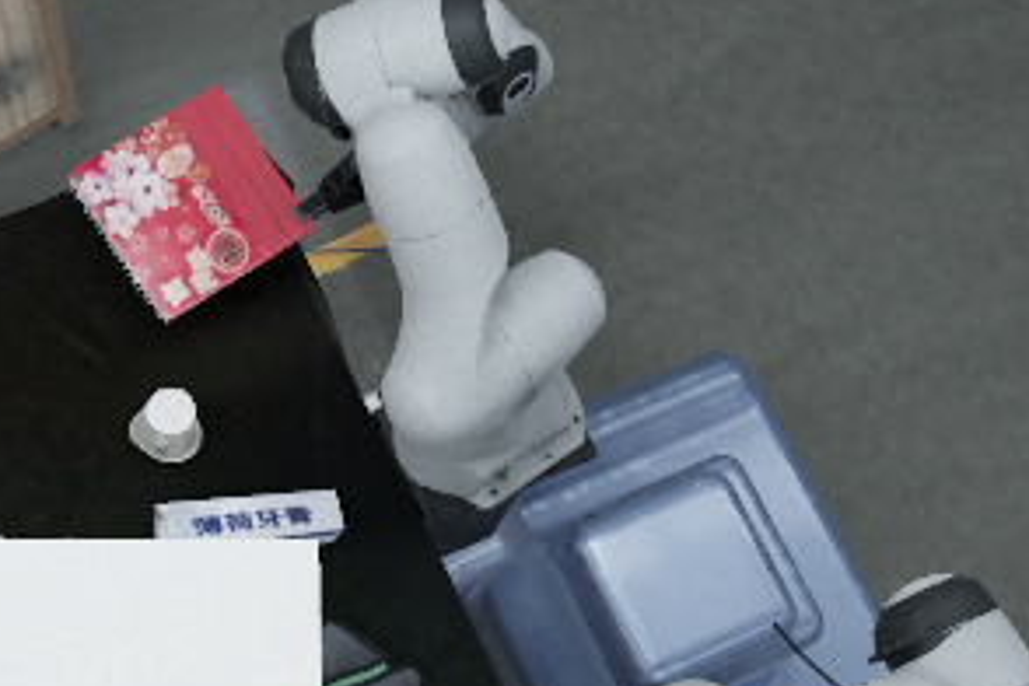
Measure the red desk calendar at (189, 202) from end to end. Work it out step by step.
True size ≈ 21.1 cm
Edges: (112, 252), (265, 154)
Size in the image = √((265 - 112)² + (252 - 154)²) = 182 px
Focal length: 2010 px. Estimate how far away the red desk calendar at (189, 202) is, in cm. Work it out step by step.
Distance from the camera = focal length · true size / size in the image = 2010 · 21.1 / 182 = 233.0 cm
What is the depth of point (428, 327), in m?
1.941
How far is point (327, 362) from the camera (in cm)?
238.0
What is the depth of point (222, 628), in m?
1.705
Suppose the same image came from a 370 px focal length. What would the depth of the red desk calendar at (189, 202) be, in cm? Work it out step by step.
Distance from the camera = focal length · true size / size in the image = 370 · 21.1 / 182 = 42.9 cm
